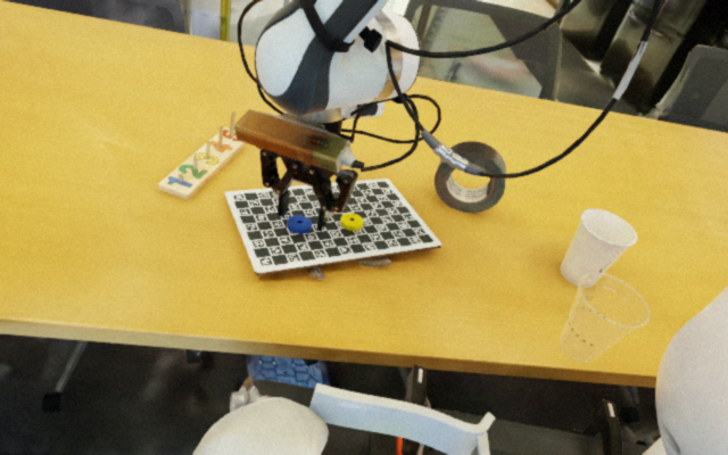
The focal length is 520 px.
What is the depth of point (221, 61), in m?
1.21
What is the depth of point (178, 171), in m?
0.85
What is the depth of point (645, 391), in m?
2.04
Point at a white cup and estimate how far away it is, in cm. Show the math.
Pixel: (590, 239)
Opposite edges: (562, 274), (619, 217)
Size in pixels = √((619 − 562)² + (274 − 217)²) = 81 px
Physical size ≈ 12.9 cm
Depth = focal length × physical size ÷ size in pixels = 520 × 12.9 ÷ 81 = 82.8 cm
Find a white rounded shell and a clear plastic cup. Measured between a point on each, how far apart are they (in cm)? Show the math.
White rounded shell: pixel (256, 431), depth ≈ 38.0 cm
Clear plastic cup: pixel (611, 309), depth ≈ 72.3 cm
Offset across the image ≈ 42.7 cm
Depth offset = 72.3 − 38.0 = 34.3 cm
Distance = √(offset across the image² + depth offset²) = √(42.7² + 34.3²) = 54.8 cm
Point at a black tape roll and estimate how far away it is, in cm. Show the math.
Pixel: (487, 195)
Opposite edges: (434, 180), (499, 200)
Size in pixels = √((499 − 434)² + (200 − 180)²) = 68 px
Physical size ≈ 11.9 cm
Depth = focal length × physical size ÷ size in pixels = 520 × 11.9 ÷ 68 = 91.0 cm
